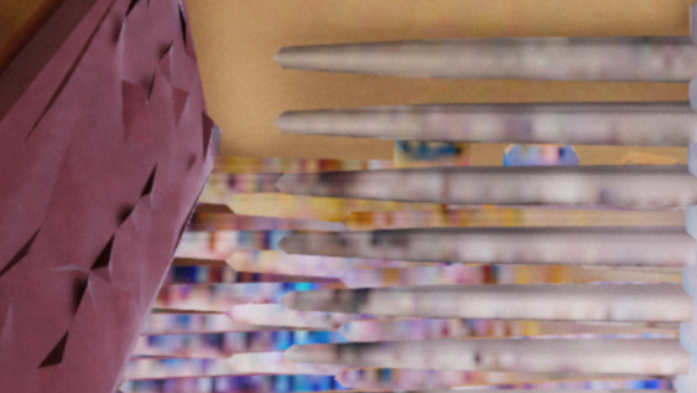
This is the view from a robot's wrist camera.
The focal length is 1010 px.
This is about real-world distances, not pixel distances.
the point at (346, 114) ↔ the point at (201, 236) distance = 1.9 centimetres
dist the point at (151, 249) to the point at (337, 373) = 3.3 centimetres
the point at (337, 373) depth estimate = 9.8 centimetres
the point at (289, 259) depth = 9.4 centimetres
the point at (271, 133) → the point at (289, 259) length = 1.4 centimetres
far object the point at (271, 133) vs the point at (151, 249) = the point at (271, 133)
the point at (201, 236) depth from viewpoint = 9.5 centimetres
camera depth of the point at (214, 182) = 9.4 centimetres
